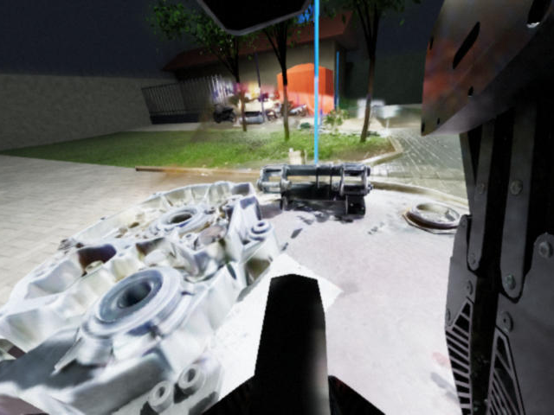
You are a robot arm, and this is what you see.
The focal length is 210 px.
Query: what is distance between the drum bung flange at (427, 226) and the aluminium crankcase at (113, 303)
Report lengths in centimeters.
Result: 34.0 cm
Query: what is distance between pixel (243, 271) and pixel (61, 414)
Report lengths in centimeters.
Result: 12.5 cm
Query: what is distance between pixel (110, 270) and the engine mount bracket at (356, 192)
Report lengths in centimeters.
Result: 32.1 cm
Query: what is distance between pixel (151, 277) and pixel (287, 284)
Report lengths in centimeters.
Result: 11.6 cm
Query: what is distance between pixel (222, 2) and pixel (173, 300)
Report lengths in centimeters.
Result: 17.4 cm
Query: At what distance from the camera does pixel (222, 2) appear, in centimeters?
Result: 10.6 cm
